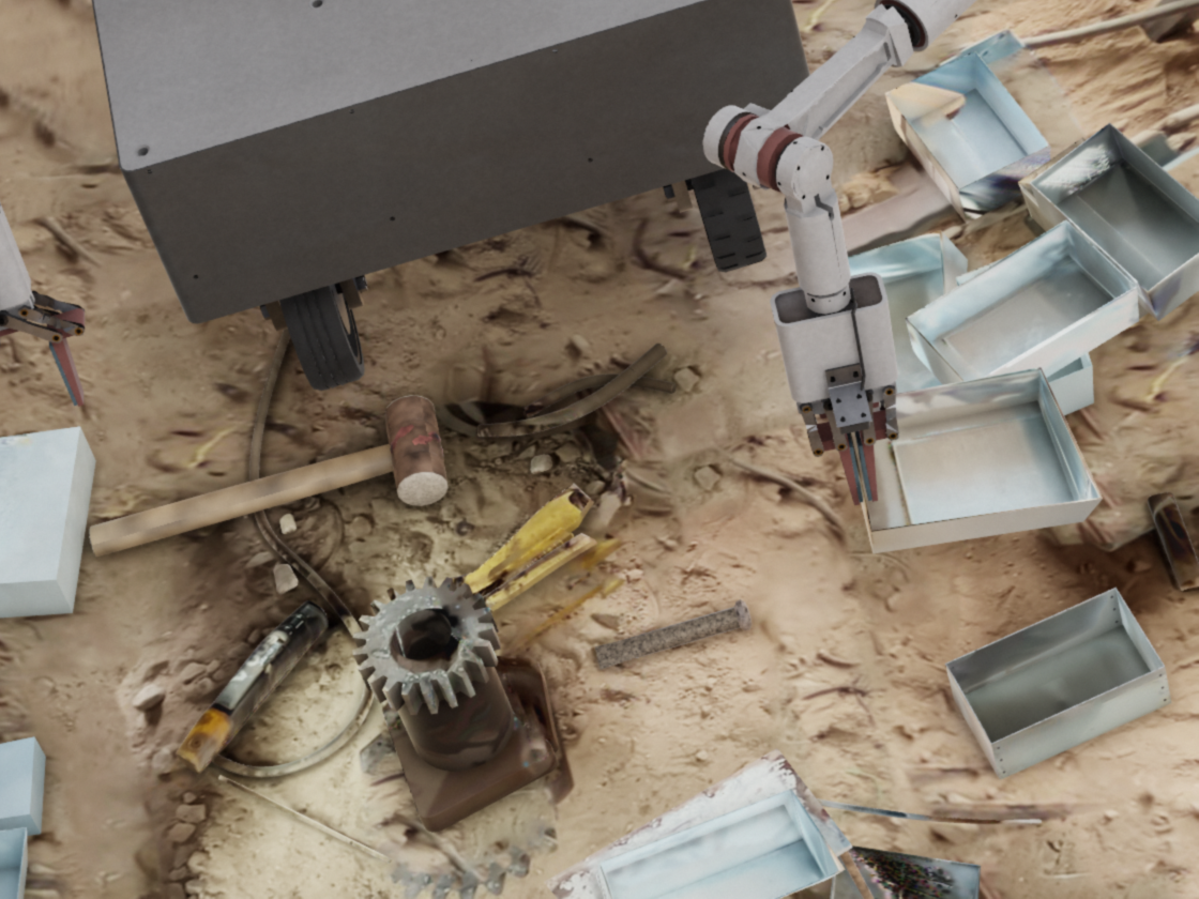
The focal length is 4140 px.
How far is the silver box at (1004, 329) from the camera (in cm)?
345.0
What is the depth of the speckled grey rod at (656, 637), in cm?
346.3
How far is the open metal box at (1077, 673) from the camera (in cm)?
330.8
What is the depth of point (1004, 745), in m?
3.23
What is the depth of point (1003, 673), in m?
3.31
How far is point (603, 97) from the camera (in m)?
3.36
